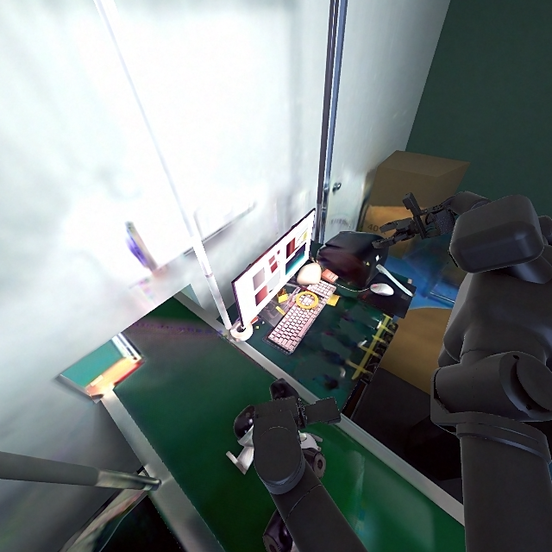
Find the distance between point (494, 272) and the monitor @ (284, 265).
72.0 centimetres
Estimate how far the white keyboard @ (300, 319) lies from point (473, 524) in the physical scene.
81.0 centimetres
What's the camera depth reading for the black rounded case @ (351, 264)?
114.6 centimetres
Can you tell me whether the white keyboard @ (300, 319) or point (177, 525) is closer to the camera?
point (177, 525)
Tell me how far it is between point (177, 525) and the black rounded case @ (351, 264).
110.3 centimetres
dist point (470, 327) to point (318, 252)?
88.4 centimetres
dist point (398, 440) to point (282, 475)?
112.1 centimetres
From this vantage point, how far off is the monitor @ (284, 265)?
105.6 centimetres
